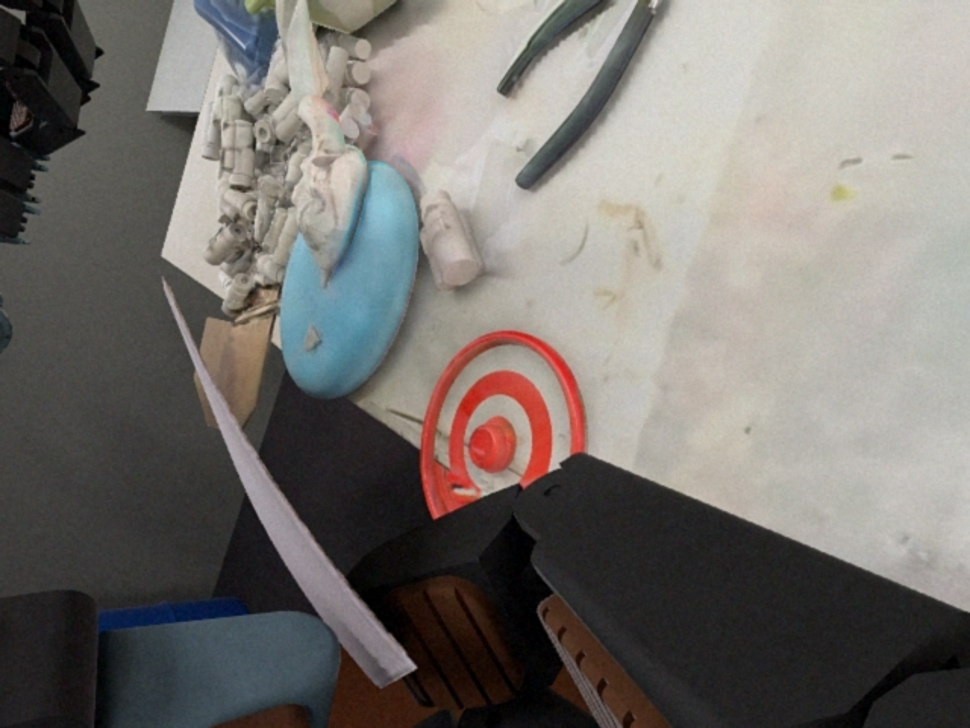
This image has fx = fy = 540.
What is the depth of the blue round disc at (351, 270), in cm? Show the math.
Real size ≈ 17.2 cm
Endpoints: (310, 395), (387, 165)
Size in pixels = √((387 - 310)² + (395 - 165)²) = 243 px
Distance = focal length · real size / size in pixels = 540 · 17.2 / 243 = 38.2 cm
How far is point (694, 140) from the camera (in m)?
0.218
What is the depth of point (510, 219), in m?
0.295
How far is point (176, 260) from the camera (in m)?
0.970
